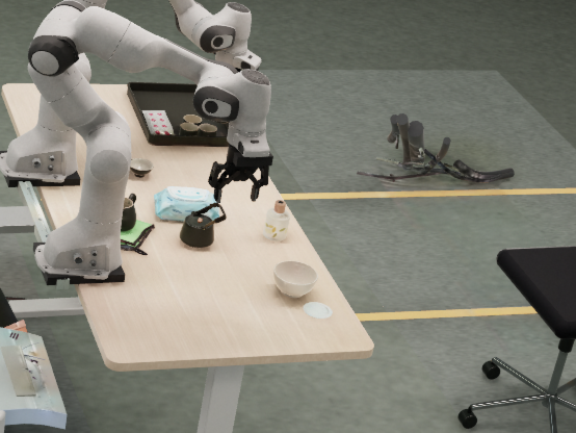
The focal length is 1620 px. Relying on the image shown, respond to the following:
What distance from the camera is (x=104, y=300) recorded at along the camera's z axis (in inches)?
159.51

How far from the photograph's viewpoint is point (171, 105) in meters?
5.07

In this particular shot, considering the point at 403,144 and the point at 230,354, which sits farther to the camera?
the point at 403,144

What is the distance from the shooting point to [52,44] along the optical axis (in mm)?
3729

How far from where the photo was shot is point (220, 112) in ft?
12.42

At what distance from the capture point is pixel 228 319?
160.34 inches

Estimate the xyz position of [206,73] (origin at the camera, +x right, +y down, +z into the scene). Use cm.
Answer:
(-19.5, -34.1, 386.2)

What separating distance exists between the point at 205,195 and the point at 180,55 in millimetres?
700

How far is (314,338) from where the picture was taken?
406.1 cm

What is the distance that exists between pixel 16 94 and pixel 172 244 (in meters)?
0.93

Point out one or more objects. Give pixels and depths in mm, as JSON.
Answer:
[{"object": "white bottle", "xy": [280, 228], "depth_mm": 4429}, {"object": "green cloth", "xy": [133, 238], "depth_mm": 4312}, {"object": "white bowl", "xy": [300, 278], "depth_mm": 4261}, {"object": "black kettle", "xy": [194, 233], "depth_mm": 4320}]

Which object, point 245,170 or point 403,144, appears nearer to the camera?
point 245,170

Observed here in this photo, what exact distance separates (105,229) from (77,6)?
58.1cm

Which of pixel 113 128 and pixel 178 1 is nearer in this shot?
pixel 113 128

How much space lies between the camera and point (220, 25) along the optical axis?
4.60 metres

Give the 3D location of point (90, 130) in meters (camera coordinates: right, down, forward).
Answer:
(-0.488, -0.213, 3.999)

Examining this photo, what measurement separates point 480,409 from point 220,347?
4.736 ft

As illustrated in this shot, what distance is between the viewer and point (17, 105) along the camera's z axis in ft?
16.09
